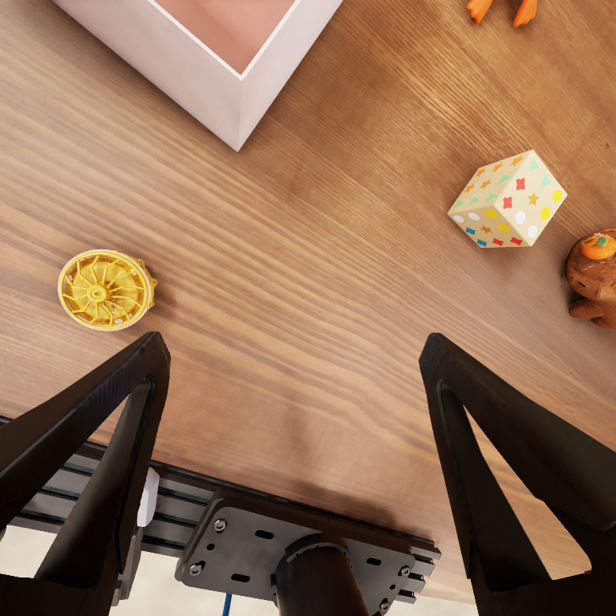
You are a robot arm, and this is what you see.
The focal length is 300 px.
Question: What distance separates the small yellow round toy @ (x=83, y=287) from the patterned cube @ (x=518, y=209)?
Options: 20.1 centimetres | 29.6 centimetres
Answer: 29.6 centimetres

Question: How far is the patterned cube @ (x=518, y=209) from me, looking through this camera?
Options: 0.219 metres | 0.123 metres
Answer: 0.219 metres

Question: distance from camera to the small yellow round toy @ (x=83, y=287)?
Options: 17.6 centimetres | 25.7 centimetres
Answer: 17.6 centimetres

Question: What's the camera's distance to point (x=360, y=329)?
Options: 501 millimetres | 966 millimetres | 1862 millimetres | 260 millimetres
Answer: 260 millimetres

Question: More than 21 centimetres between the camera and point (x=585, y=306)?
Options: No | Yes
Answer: Yes

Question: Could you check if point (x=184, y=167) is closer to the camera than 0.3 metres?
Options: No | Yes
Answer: Yes

